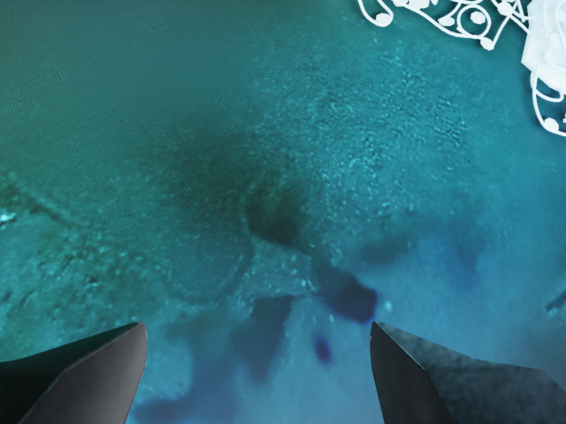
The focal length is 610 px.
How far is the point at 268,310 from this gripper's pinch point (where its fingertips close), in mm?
224

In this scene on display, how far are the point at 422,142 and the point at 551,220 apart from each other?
0.316ft

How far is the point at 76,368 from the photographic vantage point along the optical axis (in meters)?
0.063

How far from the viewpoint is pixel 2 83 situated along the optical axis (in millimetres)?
323

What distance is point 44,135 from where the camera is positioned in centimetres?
31.9

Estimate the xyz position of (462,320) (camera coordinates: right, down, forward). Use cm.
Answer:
(10.1, 6.1, 34.4)

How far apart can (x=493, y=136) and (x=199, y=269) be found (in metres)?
0.214

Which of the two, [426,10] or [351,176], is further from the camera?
[426,10]

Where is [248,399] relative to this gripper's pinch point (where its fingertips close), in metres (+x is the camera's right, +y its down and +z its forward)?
(-0.013, 0.072, 0.203)

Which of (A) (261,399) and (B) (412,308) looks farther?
(B) (412,308)

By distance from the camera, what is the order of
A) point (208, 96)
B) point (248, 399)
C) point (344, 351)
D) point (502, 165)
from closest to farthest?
1. point (248, 399)
2. point (344, 351)
3. point (208, 96)
4. point (502, 165)

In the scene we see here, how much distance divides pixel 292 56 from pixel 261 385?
19.9 centimetres

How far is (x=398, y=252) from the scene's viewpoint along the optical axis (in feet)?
1.144

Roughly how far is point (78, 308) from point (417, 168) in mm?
210

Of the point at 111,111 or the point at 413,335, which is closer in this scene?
the point at 413,335

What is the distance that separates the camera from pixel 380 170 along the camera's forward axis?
365 millimetres

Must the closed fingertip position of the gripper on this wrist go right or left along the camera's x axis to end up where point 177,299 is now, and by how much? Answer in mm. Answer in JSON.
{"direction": "left", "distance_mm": 49}

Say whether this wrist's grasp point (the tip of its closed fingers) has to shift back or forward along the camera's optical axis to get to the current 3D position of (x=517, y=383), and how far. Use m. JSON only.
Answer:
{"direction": "back", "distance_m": 0.038}

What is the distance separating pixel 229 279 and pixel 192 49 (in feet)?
0.461

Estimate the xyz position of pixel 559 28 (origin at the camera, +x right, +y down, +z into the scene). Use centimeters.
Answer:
(19.0, -12.6, 41.9)

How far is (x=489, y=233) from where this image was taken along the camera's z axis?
370 millimetres

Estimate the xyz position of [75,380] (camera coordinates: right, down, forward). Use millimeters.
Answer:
(-21, 17, 62)

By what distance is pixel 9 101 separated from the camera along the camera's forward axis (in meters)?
0.320

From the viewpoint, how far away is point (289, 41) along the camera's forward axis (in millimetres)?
382

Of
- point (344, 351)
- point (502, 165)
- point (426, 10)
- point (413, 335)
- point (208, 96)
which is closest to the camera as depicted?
point (413, 335)

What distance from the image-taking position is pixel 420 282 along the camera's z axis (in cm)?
34.6

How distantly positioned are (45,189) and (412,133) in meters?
0.217
